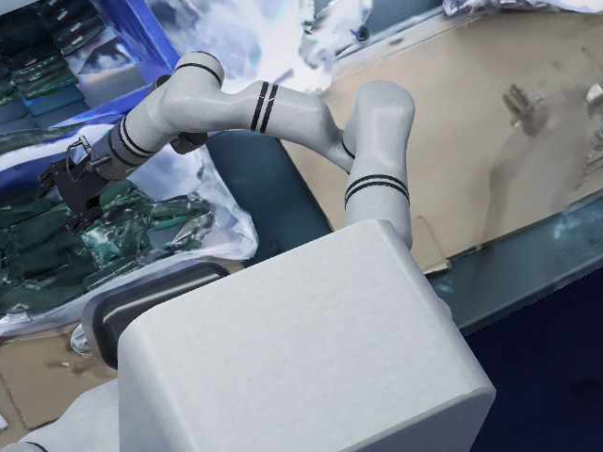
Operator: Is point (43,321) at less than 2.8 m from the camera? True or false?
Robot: true
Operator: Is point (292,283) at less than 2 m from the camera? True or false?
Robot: true
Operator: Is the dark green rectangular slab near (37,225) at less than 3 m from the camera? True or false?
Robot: true
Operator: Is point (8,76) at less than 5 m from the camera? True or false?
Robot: true
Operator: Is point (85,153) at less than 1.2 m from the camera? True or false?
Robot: false
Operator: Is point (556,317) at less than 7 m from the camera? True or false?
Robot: true
